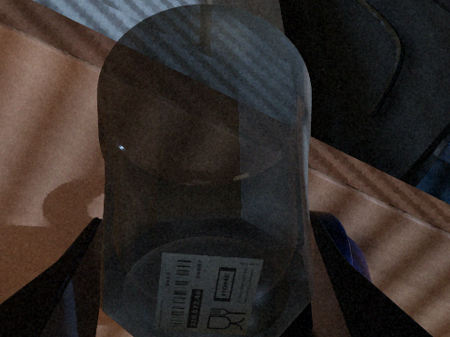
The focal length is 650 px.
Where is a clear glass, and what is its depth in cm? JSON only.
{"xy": [211, 67], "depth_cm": 21.2}
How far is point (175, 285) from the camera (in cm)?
17.9
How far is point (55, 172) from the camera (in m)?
0.32
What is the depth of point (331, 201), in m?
0.33
